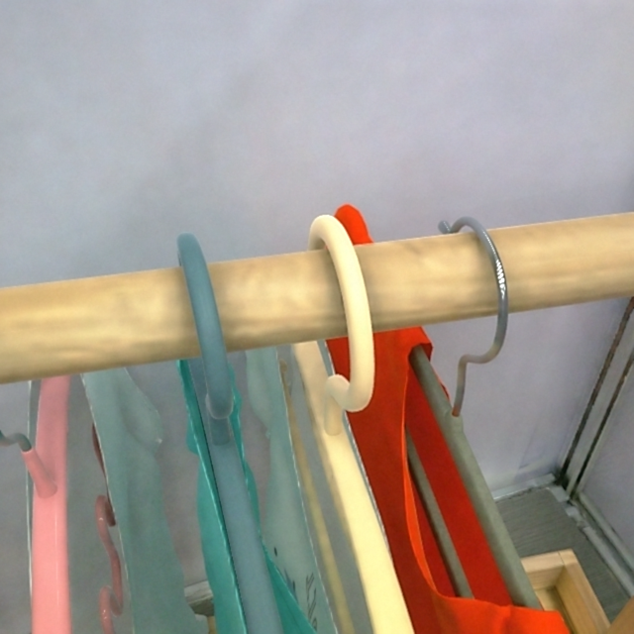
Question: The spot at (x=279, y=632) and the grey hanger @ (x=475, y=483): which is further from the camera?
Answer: the grey hanger @ (x=475, y=483)

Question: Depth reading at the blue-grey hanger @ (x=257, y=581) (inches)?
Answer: 8.3 inches

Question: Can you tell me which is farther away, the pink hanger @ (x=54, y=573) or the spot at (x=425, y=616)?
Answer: the spot at (x=425, y=616)

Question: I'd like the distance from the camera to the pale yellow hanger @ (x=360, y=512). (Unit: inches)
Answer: 9.2 inches

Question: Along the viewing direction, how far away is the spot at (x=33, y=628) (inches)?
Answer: 7.9 inches

